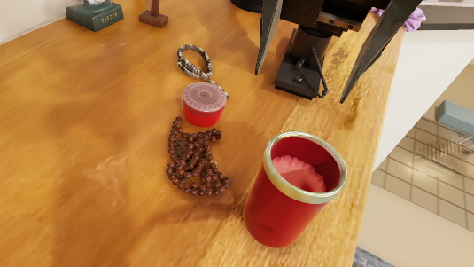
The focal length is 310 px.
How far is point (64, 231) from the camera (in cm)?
31.8
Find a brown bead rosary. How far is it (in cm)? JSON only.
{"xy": [179, 159], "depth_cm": 39.0}
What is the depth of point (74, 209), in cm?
33.5
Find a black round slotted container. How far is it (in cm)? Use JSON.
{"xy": [252, 5], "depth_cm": 73.7}
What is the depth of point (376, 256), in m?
1.32
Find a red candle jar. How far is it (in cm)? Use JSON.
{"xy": [314, 170], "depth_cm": 31.5}
